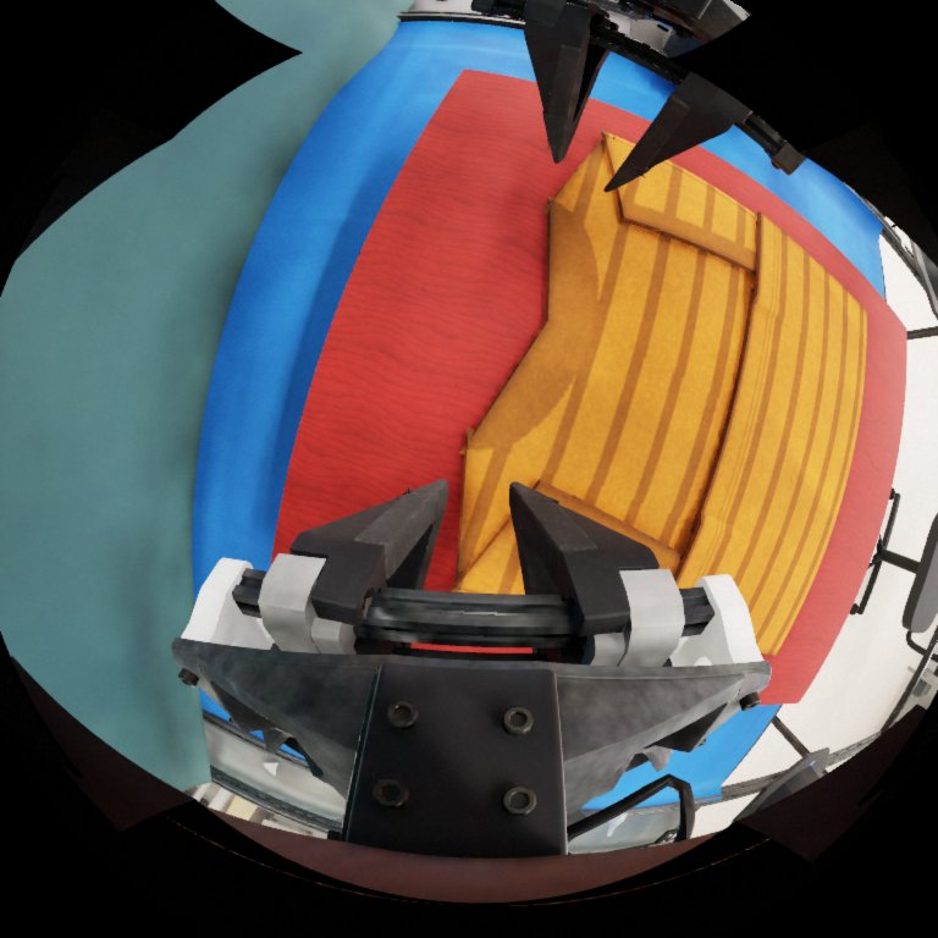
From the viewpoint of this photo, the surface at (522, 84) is 6 inches away.
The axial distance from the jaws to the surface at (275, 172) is 8 inches.
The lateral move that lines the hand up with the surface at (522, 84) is 1 inch to the right.
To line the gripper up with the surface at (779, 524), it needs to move 8 inches to the right.
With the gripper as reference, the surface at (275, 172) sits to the left.
